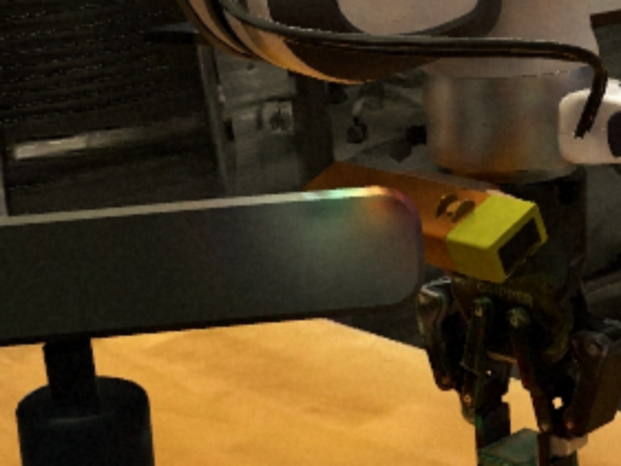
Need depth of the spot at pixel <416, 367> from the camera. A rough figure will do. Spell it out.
forty-nine inches
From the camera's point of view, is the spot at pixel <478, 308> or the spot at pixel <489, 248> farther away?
the spot at pixel <478, 308>
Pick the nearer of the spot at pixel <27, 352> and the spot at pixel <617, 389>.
the spot at pixel <617, 389>
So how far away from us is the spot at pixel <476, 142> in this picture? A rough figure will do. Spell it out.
thirty inches
